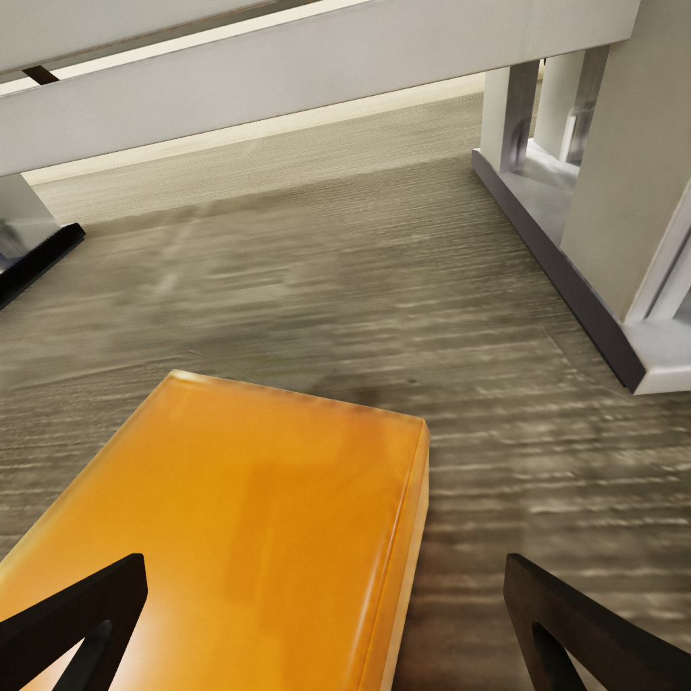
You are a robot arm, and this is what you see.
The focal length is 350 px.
1. Looking at this photo, what's the depth of point (460, 416) (metres)?
Point (460, 416) sits about 0.44 m away.
2. Looking at this photo, what's the depth of point (478, 103) (metres)?
Point (478, 103) sits about 1.50 m away.
3. Looking at this photo, what's the depth of point (135, 530) (metres)?
Point (135, 530) sits about 0.24 m away.
4. Looking at this photo, what's the depth of point (133, 200) (metres)?
Point (133, 200) sits about 1.40 m away.
5. Looking at this photo, what's the depth of point (266, 336) (metres)?
Point (266, 336) sits about 0.62 m away.
6. Looking at this photo, what's the depth of point (169, 635) (metres)?
Point (169, 635) sits about 0.19 m away.
7. Where along the depth axis is point (209, 536), counting from the camera (metres)?
About 0.22 m from the camera.
